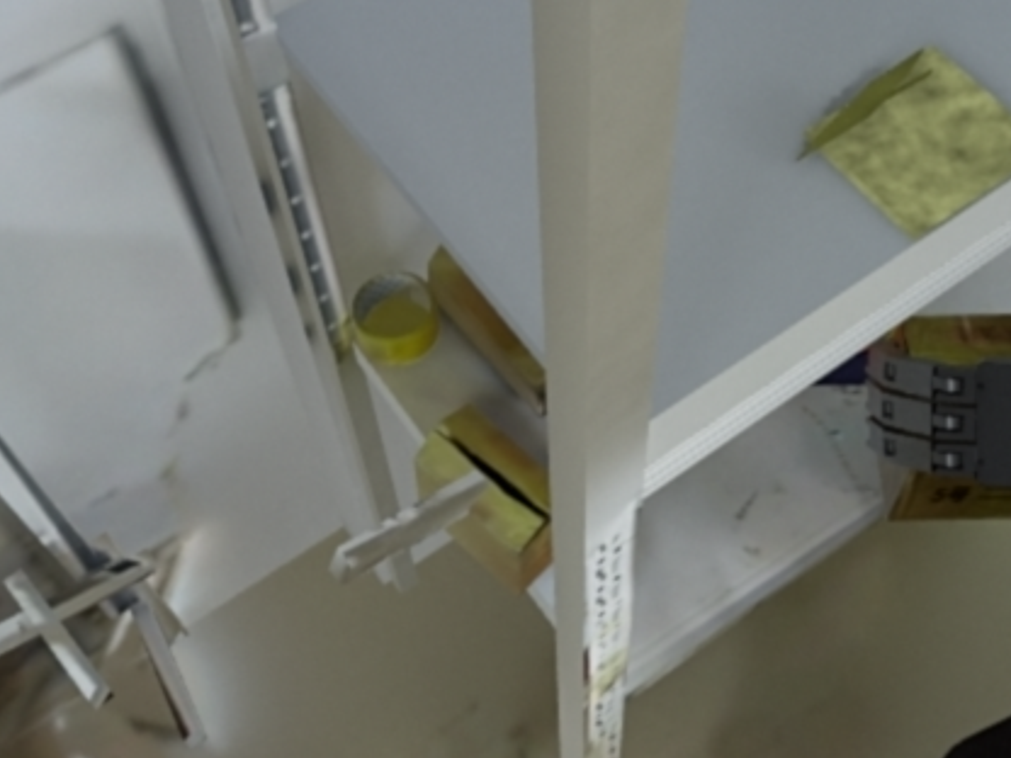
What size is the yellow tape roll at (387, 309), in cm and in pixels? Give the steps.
Real span ≈ 10.2 cm
Opposite edges: (396, 272), (396, 366)
Span in pixels = 366 - 272 = 94 px
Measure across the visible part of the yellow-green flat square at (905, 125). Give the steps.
Real span ≈ 11.1 cm
Opposite edges: (874, 79), (960, 208)
Span in pixels = √((960 - 874)² + (208 - 79)²) = 155 px
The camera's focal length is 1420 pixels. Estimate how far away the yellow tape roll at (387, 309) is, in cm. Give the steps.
Distance = focal length · real span / span in pixels = 1420 · 10.2 / 94 = 154.1 cm
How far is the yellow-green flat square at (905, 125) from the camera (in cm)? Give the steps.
Distance = focal length · real span / span in pixels = 1420 · 11.1 / 155 = 101.7 cm
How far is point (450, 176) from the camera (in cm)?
105.0
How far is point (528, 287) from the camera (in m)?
0.995
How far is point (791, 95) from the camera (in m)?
1.088
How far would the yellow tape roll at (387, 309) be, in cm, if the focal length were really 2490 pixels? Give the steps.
Distance = focal length · real span / span in pixels = 2490 · 10.2 / 94 = 270.2 cm
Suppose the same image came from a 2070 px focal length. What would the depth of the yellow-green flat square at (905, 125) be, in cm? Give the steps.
Distance = focal length · real span / span in pixels = 2070 · 11.1 / 155 = 148.2 cm
